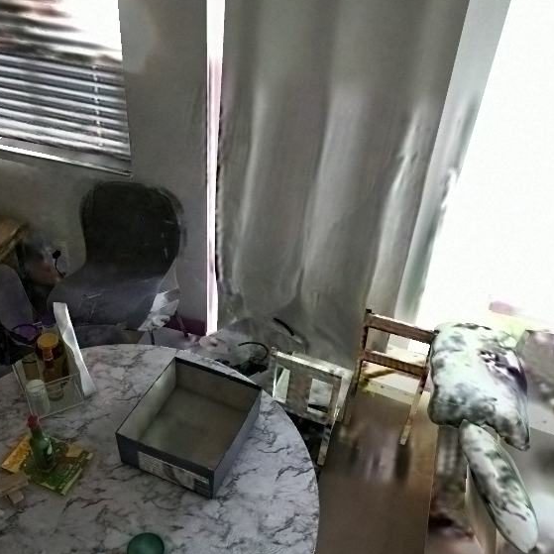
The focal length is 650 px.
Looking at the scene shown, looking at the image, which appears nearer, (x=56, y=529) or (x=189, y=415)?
(x=56, y=529)

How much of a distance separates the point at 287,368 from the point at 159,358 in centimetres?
54.9

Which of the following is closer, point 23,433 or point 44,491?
point 44,491

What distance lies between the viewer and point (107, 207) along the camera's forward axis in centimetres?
268.6

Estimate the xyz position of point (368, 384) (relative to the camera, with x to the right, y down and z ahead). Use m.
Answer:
(0.362, 0.426, 2.586)

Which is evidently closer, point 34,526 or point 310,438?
point 34,526

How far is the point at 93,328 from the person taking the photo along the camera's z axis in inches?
95.75

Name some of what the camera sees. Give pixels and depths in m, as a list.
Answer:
- dark grey box [196,429]: 1.730 m
- chair [128,272]: 2.738 m

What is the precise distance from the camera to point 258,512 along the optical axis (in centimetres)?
154.8

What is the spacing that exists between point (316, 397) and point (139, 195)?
108.6 centimetres

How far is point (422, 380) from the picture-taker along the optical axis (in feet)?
8.06

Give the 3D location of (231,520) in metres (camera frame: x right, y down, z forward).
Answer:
(-0.109, 0.584, 1.524)

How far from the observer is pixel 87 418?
1.73 meters

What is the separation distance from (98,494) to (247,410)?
45.8cm

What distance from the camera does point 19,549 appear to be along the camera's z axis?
1419 millimetres

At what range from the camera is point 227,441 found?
1.71 metres

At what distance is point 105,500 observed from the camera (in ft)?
5.04

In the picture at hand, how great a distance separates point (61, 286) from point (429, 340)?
57.14 inches
